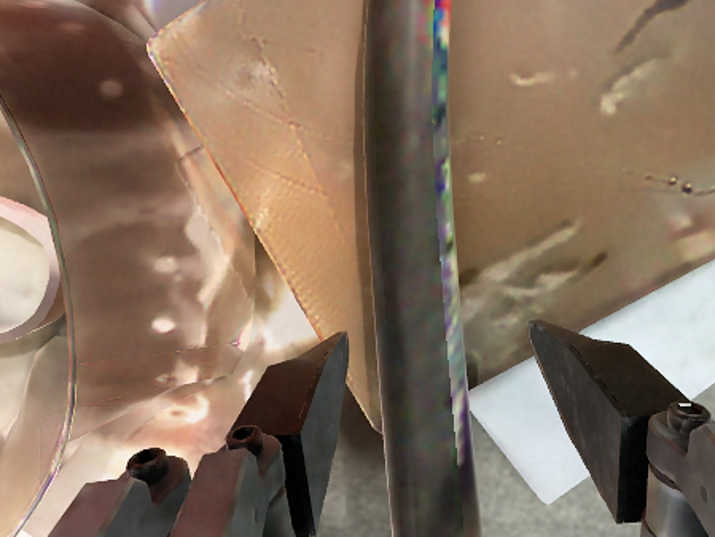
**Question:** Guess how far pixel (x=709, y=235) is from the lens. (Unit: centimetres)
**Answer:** 16.0

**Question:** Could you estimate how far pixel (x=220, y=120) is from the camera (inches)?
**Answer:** 7.0

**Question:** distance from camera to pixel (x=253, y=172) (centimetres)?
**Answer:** 17.8

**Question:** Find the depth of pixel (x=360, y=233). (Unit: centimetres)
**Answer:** 17.6

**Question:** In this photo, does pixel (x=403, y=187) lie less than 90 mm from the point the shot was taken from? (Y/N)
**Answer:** N

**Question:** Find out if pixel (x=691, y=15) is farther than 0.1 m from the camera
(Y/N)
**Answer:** Y

